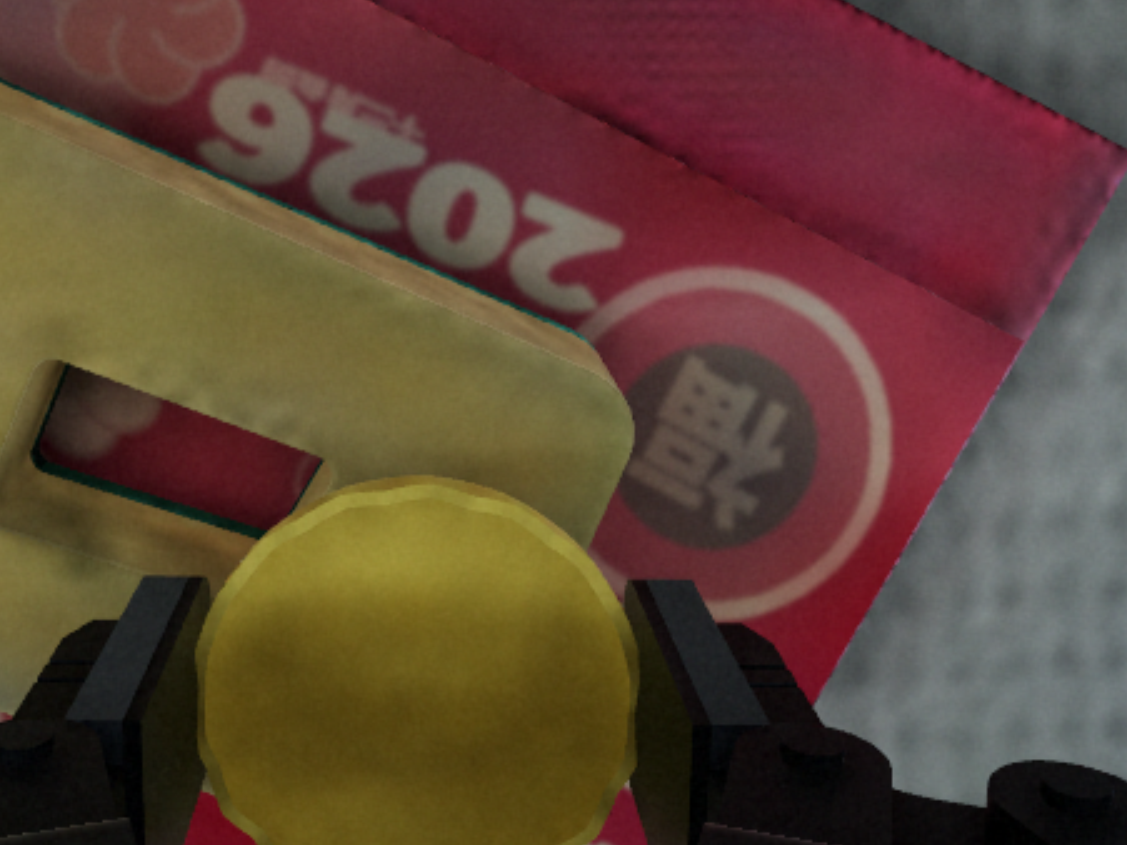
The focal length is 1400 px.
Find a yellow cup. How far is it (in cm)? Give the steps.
Location: (473, 676)
Opposite edges: (198, 695), (637, 695)
Apparent size = 637 - 198 = 439 px
Actual size ≈ 4.7 cm
Distance from the camera = focal length · actual size / apparent size = 1400 · 4.7 / 439 = 15.0 cm
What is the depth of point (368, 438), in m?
0.168
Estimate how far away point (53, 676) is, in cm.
13.6
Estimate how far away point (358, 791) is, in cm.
16.2
